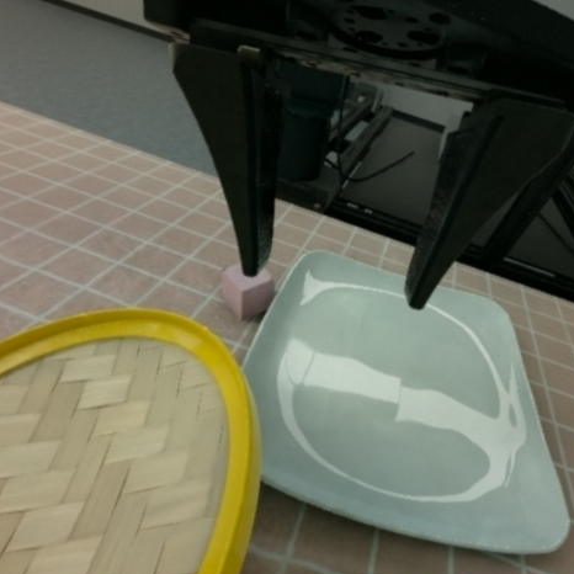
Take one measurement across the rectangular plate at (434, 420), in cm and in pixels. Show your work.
Real size ≈ 24.1 cm
Edges: (245, 357), (547, 446)
Size in the image = sqrt((547 - 245)^2 + (446 - 357)^2) = 315 px
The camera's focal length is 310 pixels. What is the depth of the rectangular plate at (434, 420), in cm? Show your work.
Depth = focal length * real size / size in the image = 310 * 24.1 / 315 = 23.7 cm
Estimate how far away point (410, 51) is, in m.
0.111
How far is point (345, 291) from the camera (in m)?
0.321
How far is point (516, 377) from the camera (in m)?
0.280
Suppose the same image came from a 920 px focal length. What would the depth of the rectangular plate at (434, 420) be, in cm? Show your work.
Depth = focal length * real size / size in the image = 920 * 24.1 / 315 = 70.4 cm
